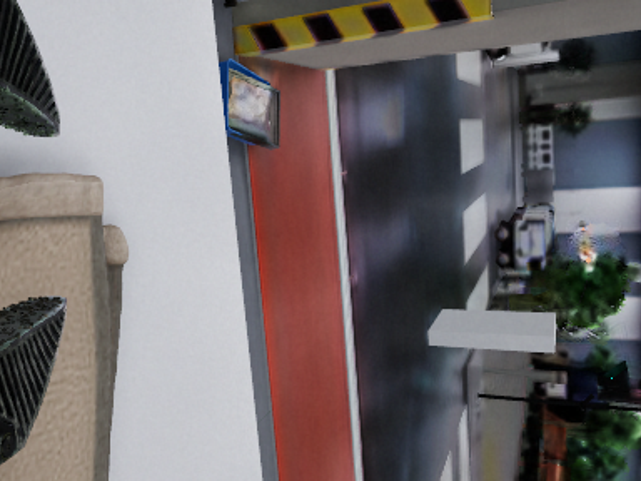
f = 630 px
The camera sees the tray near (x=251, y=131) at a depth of 193.4 centimeters.
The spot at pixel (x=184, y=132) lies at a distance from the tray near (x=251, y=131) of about 163.1 centimeters.
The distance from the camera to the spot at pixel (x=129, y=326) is 29.2 centimeters.
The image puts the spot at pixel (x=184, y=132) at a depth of 33.4 centimeters.
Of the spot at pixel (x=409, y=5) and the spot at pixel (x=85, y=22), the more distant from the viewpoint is the spot at pixel (x=409, y=5).
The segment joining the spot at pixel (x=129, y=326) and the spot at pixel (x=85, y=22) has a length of 13.7 centimeters.
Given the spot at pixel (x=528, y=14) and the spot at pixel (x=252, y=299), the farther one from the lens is the spot at pixel (x=252, y=299).
